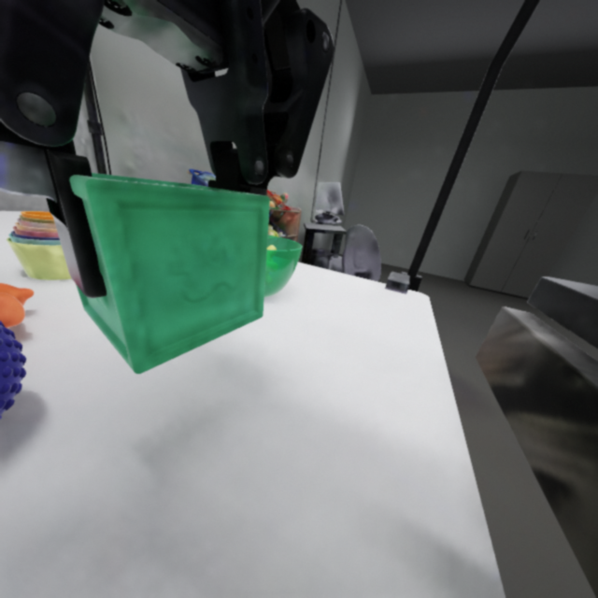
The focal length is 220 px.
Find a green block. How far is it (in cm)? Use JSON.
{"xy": [188, 263], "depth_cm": 6.9}
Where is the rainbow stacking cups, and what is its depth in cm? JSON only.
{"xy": [36, 263], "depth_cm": 28.9}
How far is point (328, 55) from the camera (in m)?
0.10
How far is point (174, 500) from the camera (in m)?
0.11
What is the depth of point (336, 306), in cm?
35.7
